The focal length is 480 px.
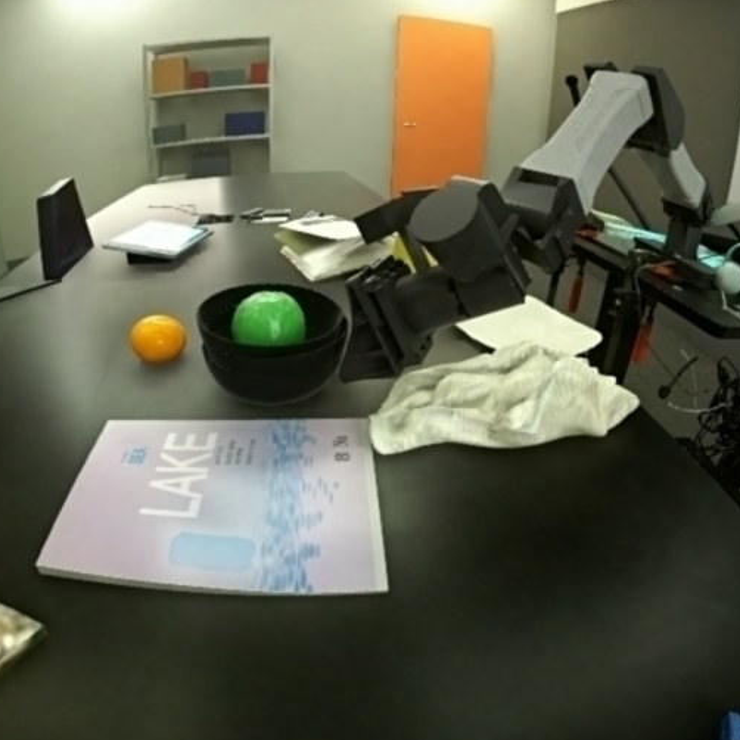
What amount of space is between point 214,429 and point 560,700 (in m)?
0.41

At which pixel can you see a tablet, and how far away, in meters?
[173,243], 1.015 meters

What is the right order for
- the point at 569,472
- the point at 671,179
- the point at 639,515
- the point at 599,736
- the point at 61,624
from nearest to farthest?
the point at 599,736 < the point at 61,624 < the point at 639,515 < the point at 569,472 < the point at 671,179

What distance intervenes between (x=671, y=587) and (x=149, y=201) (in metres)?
2.24

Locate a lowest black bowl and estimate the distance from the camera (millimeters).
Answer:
[291, 388], 486 millimeters

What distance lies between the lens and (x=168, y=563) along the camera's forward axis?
32.0 centimetres

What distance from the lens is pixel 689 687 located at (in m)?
0.23

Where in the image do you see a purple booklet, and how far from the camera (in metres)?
[180,476], 0.414 metres

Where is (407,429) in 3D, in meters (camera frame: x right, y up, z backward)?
(0.036, -0.058, -0.455)

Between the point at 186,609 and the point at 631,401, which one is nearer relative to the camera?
the point at 186,609

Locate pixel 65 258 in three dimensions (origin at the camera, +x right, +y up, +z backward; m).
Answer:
(-0.745, 0.282, -0.982)

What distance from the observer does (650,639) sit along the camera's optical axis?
0.27 m

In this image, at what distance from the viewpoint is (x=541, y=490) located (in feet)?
1.36

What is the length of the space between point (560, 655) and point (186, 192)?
2320 millimetres

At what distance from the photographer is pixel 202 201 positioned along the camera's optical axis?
70.54 inches

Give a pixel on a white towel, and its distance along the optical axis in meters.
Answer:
(420,403), 0.495 meters

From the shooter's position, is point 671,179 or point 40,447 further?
point 671,179

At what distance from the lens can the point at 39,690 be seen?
215 millimetres

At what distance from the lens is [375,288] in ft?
1.32

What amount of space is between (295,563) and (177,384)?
318 millimetres

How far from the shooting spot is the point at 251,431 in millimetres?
480
